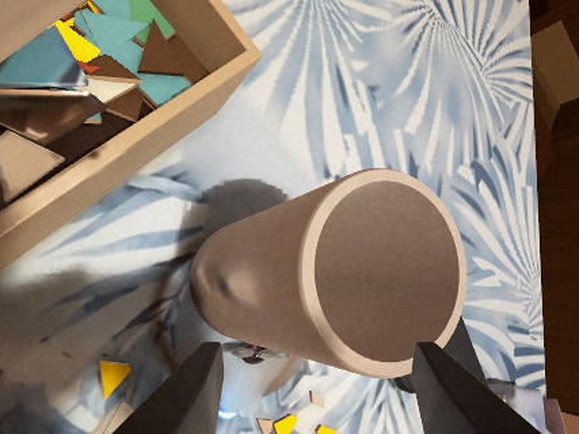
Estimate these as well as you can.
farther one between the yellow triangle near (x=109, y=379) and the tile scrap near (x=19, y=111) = yellow triangle
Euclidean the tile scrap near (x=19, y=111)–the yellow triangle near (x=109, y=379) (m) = 0.153
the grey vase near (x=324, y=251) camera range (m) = 0.267
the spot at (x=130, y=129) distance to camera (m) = 0.177
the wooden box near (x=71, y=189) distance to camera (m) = 0.167
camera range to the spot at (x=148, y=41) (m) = 0.222
